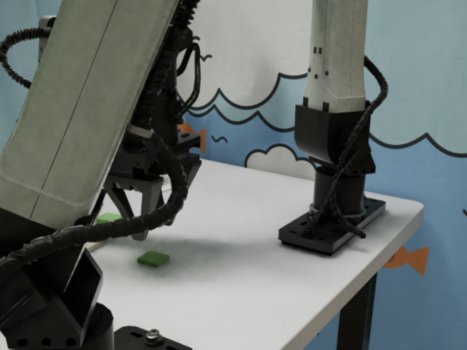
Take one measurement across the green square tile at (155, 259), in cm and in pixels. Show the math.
True size ≈ 2.7 cm
Endpoints: (140, 256), (165, 262)
Size in the image = √((165 - 140)² + (262 - 256)²) = 26 px
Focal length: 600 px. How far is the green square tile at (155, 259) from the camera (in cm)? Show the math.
Depth = focal length × true size / size in the image = 600 × 2.7 / 26 = 62.3 cm
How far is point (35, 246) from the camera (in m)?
0.291
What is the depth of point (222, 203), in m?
0.844
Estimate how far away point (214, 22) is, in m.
1.006
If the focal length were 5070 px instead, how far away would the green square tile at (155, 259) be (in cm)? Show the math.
Depth = focal length × true size / size in the image = 5070 × 2.7 / 26 = 526.5 cm
